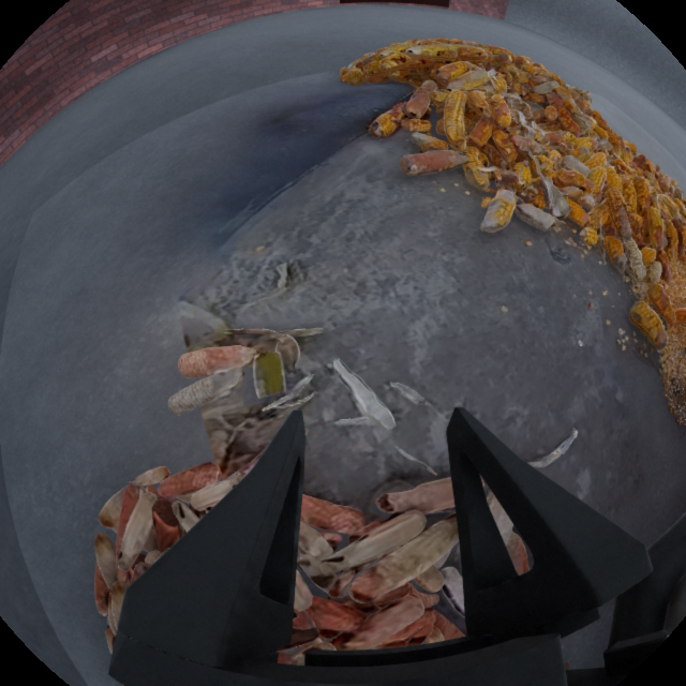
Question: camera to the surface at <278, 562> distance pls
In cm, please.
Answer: 7.2

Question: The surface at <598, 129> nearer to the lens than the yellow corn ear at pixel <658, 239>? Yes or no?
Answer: no

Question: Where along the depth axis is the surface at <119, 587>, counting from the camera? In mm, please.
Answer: 156

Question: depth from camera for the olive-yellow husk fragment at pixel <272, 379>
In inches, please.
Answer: 10.2

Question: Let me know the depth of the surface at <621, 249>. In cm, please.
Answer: 31.3

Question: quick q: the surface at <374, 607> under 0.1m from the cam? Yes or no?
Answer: no

